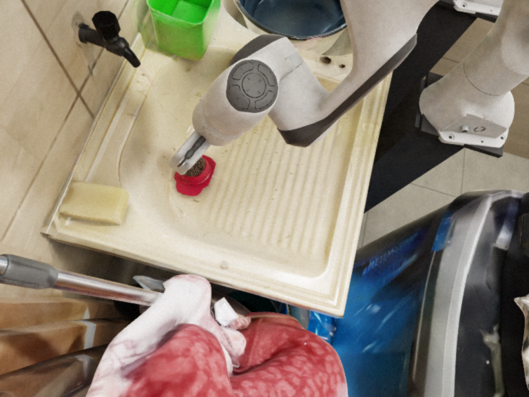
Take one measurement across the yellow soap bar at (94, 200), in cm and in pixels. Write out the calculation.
True span ≈ 6.6 cm
Endpoints: (91, 220), (97, 184)
Span in pixels = √((97 - 91)² + (220 - 184)²) = 36 px
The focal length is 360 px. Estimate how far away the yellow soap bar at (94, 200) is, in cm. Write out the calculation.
Distance = focal length × true span / span in pixels = 360 × 6.6 / 36 = 66.0 cm
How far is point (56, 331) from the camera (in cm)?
60.9
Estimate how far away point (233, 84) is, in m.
0.462
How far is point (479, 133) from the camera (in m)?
0.829
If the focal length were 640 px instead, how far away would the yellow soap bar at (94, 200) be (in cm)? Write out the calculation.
Distance = focal length × true span / span in pixels = 640 × 6.6 / 36 = 117.3 cm
